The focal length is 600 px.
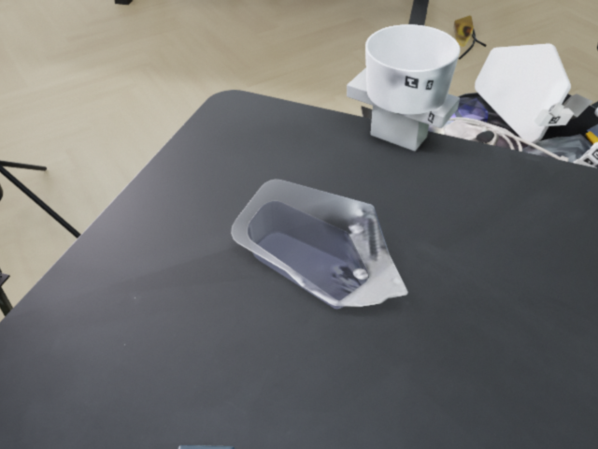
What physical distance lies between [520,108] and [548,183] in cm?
48.2

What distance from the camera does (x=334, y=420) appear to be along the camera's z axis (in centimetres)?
57.4

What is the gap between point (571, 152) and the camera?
120.7 centimetres

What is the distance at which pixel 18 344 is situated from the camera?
0.645 meters

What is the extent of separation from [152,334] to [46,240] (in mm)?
1276

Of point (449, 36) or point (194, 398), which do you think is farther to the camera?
point (449, 36)

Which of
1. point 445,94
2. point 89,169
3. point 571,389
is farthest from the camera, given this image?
point 89,169

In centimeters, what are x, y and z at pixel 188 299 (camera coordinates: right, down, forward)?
(-12.5, 8.5, 68.2)

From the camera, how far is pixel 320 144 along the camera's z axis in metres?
0.881

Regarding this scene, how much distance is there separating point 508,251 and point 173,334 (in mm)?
407

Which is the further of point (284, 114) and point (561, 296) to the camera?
point (284, 114)

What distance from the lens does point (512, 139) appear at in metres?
1.267

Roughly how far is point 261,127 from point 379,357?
0.433 meters

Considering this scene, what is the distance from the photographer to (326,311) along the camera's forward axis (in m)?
0.666

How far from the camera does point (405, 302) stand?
67.2 cm

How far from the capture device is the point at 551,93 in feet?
3.893

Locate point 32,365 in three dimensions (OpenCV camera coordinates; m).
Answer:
(-0.276, 0.145, 0.627)
